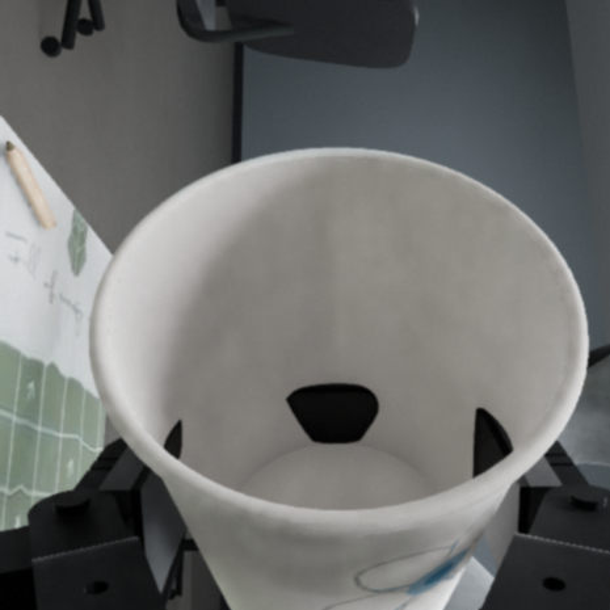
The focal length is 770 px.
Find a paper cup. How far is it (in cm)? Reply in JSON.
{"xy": [291, 294], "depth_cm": 15.9}
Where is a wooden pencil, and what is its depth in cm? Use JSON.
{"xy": [15, 160], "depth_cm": 54.7}
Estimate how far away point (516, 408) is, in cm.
13.3
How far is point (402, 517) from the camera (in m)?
0.087
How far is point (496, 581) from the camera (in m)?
0.083
